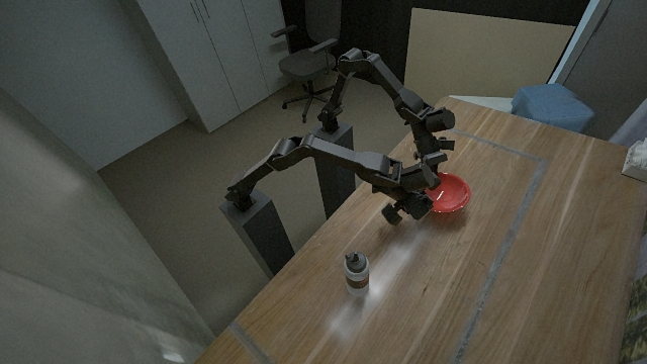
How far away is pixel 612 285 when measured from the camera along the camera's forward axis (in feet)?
2.22

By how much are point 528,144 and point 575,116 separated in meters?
1.08

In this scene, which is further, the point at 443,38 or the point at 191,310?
the point at 443,38

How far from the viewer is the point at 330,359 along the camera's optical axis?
0.65 meters

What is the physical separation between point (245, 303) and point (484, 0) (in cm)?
256.2

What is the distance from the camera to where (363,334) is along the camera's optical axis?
2.210ft

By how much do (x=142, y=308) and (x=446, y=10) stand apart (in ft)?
8.60

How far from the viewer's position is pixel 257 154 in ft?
8.23

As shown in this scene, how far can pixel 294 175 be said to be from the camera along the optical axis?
227.3cm

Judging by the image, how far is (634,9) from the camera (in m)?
1.52

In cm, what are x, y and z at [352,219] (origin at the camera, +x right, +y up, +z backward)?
(9.4, -12.4, -89.4)

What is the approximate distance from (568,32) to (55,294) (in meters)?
2.67

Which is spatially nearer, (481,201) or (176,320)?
(481,201)

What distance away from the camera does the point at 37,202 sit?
0.94m

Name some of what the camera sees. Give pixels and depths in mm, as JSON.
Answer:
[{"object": "white box", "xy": [629, 166], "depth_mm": 855}, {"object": "white bottle", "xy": [352, 274], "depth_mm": 631}]

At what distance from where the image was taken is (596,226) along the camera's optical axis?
0.78 meters

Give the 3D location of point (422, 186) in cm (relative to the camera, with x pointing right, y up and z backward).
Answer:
(23.5, -1.1, -65.2)

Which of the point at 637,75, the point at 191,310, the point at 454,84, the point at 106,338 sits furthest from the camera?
the point at 454,84
